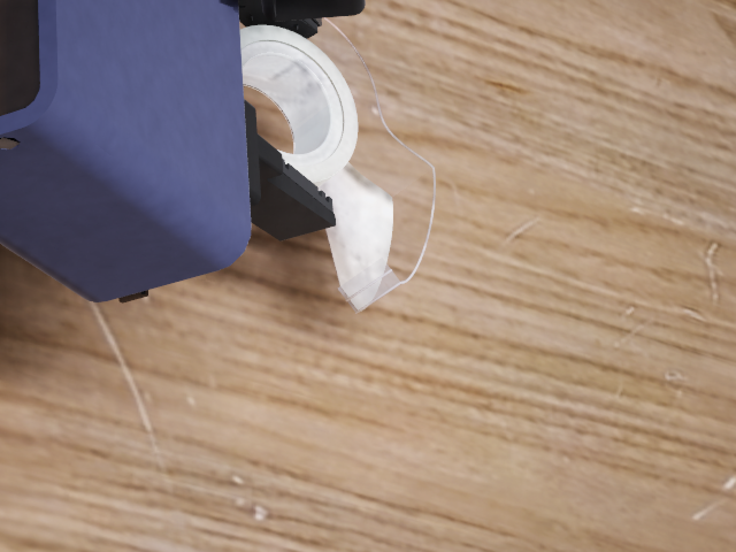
In this photo, of the spot at (205, 85) and the spot at (483, 466), the more distant one is the spot at (483, 466).
In this photo, of the spot at (429, 370) and the spot at (215, 151), the more distant one is the spot at (429, 370).
The camera depth at the spot at (316, 135) is 0.745 m.
The camera is separated from the spot at (400, 133) by 0.831 m.
